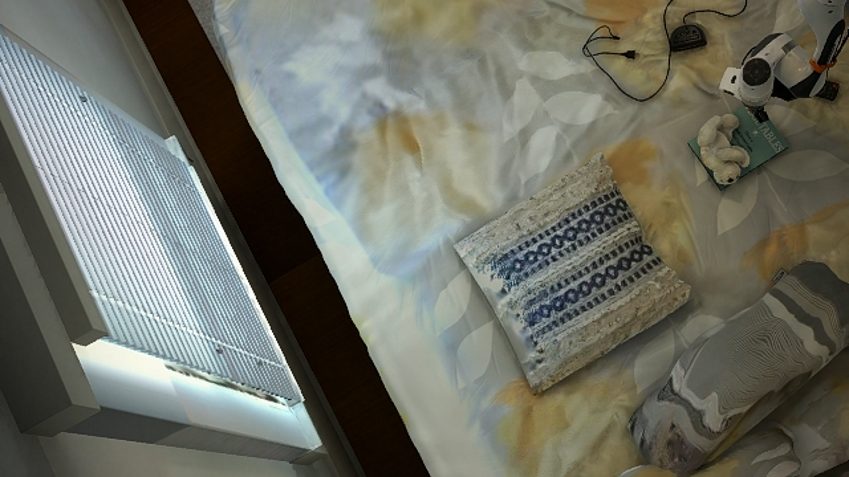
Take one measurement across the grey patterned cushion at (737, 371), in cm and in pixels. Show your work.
Physical size ≈ 67.9 cm
Edges: (640, 452), (845, 282)
Apparent size = √((845 - 640)² + (452 - 282)²) = 266 px
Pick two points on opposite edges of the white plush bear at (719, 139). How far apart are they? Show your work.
Physical size ≈ 18.6 cm
Edges: (713, 116), (732, 182)
Apparent size = √((732 - 713)² + (182 - 116)²) = 69 px
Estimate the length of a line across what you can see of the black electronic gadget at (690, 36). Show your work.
Physical size ≈ 9.6 cm
Edges: (670, 40), (704, 34)
Apparent size = √((704 - 670)² + (40 - 34)²) = 35 px
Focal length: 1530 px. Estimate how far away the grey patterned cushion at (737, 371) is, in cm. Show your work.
Distance from the camera = focal length · physical size / apparent size = 1530 · 67.9 / 266 = 390.6 cm
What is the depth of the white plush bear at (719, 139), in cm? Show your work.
Distance from the camera = focal length · physical size / apparent size = 1530 · 18.6 / 69 = 412.4 cm
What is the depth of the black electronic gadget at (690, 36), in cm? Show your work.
Distance from the camera = focal length · physical size / apparent size = 1530 · 9.6 / 35 = 419.7 cm
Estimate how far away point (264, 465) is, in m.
4.052
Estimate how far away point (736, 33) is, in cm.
422.2
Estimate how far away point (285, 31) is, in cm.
451.6
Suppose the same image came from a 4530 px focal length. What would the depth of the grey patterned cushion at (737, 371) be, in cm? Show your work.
Distance from the camera = focal length · physical size / apparent size = 4530 · 67.9 / 266 = 1156.3 cm
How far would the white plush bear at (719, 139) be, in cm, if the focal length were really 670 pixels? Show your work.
Distance from the camera = focal length · physical size / apparent size = 670 · 18.6 / 69 = 180.6 cm
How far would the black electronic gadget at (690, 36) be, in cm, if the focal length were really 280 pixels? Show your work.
Distance from the camera = focal length · physical size / apparent size = 280 · 9.6 / 35 = 76.8 cm
